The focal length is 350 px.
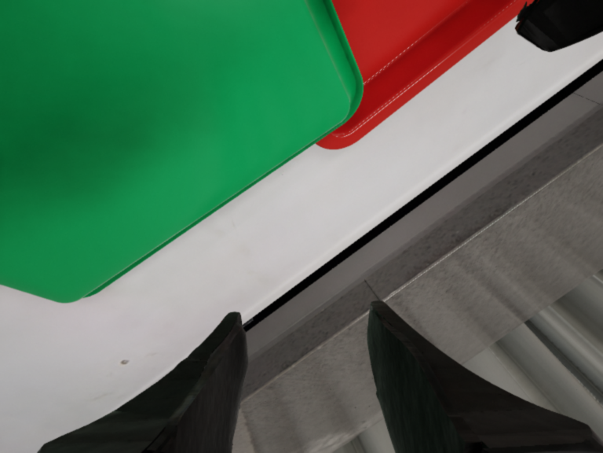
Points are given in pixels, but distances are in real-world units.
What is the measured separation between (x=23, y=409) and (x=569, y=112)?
0.758 meters

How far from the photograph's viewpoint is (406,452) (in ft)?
0.266

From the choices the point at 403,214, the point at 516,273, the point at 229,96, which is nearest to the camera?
the point at 229,96

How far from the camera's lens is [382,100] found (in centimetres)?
30.2

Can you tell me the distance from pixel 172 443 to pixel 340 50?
24.6 cm

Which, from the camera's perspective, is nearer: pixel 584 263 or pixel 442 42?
pixel 442 42

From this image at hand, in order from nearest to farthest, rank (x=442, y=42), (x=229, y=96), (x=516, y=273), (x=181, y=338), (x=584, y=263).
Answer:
(x=229, y=96) → (x=442, y=42) → (x=181, y=338) → (x=516, y=273) → (x=584, y=263)

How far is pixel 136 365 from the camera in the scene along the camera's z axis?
17.41 inches

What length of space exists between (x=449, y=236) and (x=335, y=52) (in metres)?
0.267

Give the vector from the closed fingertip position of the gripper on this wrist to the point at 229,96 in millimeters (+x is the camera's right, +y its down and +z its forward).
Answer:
(-48, -115, 92)

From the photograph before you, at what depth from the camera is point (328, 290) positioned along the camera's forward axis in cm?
46.8

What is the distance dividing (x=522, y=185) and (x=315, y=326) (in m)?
0.297

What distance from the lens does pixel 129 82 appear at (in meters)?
0.189

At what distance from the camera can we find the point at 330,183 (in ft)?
1.249

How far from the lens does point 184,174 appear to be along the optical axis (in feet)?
0.795

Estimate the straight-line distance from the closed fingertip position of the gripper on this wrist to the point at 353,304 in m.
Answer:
0.313

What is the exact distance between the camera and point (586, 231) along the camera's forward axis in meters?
0.580

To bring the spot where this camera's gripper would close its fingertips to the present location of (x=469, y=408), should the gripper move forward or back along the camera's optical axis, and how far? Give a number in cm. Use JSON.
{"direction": "back", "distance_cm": 5.9}

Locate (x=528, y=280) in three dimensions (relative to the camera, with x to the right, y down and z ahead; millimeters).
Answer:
(408, 96, 622)

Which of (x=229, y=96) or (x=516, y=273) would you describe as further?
(x=516, y=273)

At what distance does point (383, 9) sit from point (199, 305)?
1.172 feet

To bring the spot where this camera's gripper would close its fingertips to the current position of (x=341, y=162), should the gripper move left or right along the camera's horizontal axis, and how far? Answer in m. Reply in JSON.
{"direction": "right", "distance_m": 0.039}

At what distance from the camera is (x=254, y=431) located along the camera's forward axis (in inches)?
20.17

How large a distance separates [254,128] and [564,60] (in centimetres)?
41.6

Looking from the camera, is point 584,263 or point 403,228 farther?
point 584,263

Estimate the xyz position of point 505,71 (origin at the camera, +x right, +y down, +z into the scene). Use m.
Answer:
(0.227, -0.172, 0.386)

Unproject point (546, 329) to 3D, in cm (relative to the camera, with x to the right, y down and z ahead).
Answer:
(59.8, 25.2, 84.7)
